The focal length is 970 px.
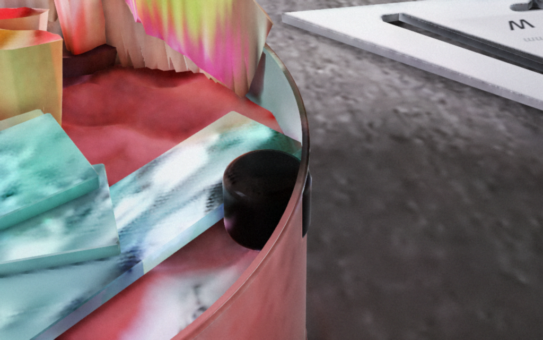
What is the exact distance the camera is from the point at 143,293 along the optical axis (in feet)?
0.826

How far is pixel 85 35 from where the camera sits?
333mm

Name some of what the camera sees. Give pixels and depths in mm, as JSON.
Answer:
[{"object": "silver triangle square", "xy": [498, 36], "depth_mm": 478}, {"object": "glass offcut", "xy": [48, 232], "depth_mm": 247}]

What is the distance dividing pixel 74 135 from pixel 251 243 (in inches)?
3.28

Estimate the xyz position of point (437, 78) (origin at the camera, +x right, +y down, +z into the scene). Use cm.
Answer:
(7.9, -4.3, 46.3)

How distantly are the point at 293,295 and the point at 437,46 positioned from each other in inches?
9.51

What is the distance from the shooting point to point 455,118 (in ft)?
1.430

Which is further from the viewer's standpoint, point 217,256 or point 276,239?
point 217,256

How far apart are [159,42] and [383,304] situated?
119 millimetres

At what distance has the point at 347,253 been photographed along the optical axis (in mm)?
362

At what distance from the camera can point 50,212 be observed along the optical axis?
25.2 centimetres

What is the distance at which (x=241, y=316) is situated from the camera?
0.744 feet

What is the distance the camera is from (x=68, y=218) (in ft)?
0.821

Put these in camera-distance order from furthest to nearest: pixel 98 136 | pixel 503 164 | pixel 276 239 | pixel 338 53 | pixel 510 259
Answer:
pixel 338 53, pixel 503 164, pixel 510 259, pixel 98 136, pixel 276 239

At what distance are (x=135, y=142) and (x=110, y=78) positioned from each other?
0.138 feet

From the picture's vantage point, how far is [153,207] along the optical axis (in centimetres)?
26.4

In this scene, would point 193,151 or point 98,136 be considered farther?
point 98,136

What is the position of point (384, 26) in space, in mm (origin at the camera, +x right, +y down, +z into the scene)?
(57, -72, 491)
